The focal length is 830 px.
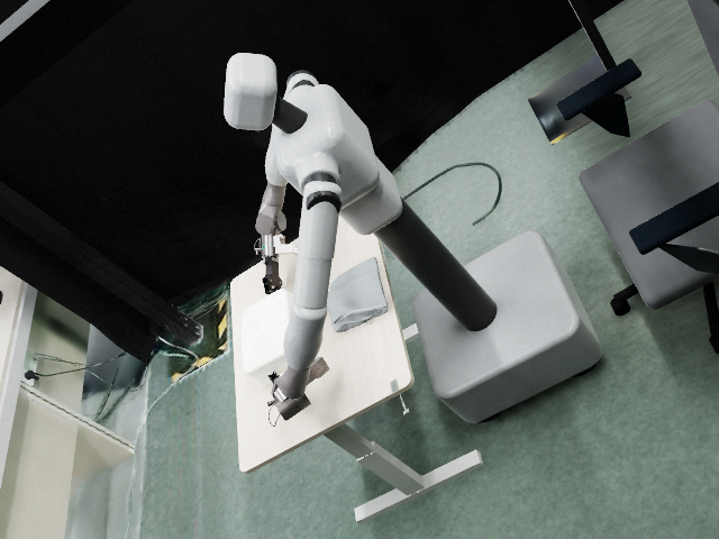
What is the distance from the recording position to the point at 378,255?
2571 mm

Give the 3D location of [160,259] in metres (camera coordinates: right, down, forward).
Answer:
(-0.937, -0.045, 3.877)

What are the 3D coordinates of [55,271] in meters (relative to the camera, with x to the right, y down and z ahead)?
(-1.313, 0.007, 3.565)

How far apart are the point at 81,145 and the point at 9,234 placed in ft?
1.597

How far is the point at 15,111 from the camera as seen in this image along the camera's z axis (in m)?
3.218

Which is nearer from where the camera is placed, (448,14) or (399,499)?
(399,499)

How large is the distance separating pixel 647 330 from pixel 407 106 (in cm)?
154.9

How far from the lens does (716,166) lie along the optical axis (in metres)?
2.342

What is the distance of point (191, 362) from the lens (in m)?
3.886

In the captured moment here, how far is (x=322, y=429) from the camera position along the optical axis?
7.549ft

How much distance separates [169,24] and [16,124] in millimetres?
749

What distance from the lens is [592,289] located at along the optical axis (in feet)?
9.231

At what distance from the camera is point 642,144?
2.545 m

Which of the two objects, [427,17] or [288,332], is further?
[427,17]

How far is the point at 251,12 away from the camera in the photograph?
10.317ft

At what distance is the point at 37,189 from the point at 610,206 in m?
2.363

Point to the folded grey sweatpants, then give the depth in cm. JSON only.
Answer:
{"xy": [344, 307], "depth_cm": 244.9}
